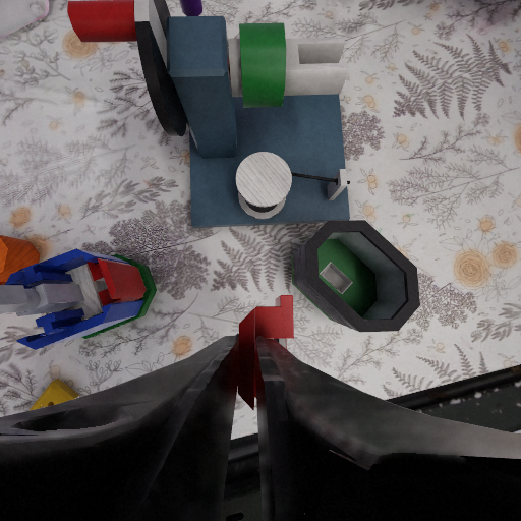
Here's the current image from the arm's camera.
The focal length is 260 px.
depth reading for the mechanical apparatus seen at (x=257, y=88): 18.2 centimeters
L/R of the octagonal container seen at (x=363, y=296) w.r.t. gripper: right
fingertip plane to the octagonal container: 13.4 centimeters
hand lateral shift for the mechanical apparatus: right 0.3 centimeters
